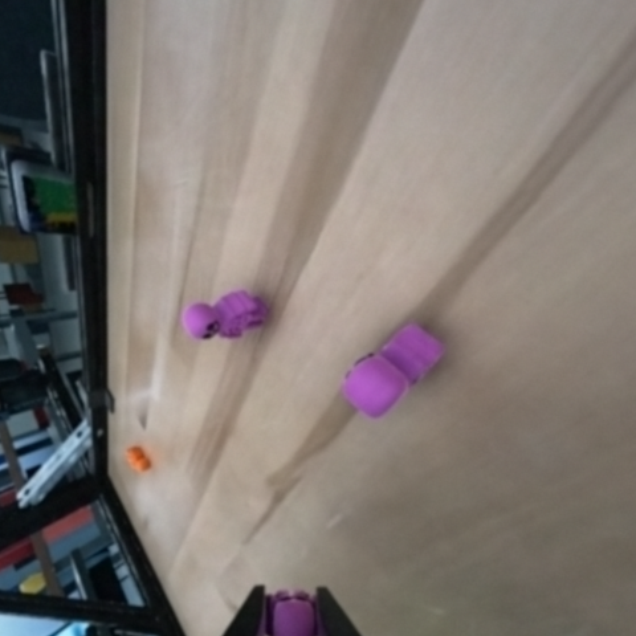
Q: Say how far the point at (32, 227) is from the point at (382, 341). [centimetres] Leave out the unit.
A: 24.6
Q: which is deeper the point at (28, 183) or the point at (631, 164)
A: point at (28, 183)
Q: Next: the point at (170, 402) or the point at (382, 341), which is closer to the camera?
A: point at (382, 341)
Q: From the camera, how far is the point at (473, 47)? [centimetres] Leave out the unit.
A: 7.6
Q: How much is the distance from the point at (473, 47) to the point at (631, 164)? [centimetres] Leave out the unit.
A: 4.0
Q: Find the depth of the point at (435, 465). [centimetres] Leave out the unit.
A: 9.2
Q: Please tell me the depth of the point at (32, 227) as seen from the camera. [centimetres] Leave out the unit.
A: 19.0
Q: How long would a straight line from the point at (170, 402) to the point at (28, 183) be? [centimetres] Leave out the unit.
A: 16.8
